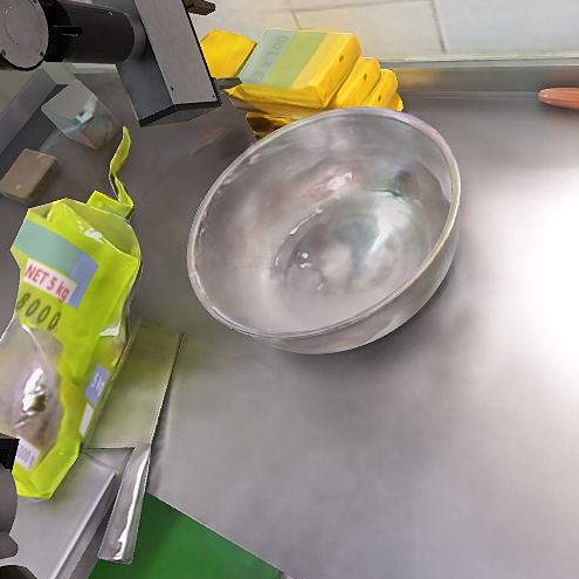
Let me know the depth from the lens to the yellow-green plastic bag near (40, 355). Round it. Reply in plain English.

Depth: 67 centimeters.

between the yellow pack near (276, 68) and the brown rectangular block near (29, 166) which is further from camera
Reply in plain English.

Farther: the brown rectangular block

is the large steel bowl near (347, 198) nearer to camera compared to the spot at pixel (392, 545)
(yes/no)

no

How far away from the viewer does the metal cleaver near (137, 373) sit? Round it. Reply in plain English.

It's roughly 70 centimeters from the lens.

